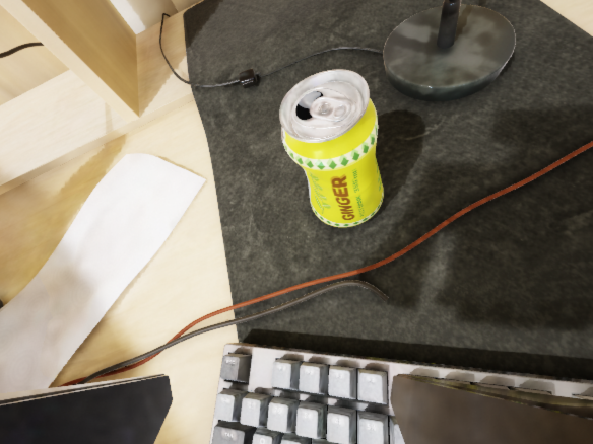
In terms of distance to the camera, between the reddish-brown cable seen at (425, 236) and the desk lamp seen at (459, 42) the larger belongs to the desk lamp.
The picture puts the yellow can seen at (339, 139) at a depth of 0.161 m.
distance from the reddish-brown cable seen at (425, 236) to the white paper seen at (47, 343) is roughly 0.388 m
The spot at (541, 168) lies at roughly 0.236 m from the camera.
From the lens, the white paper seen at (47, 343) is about 0.297 m away.
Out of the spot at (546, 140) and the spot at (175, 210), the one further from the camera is the spot at (175, 210).
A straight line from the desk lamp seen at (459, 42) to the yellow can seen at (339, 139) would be 0.228 m long.
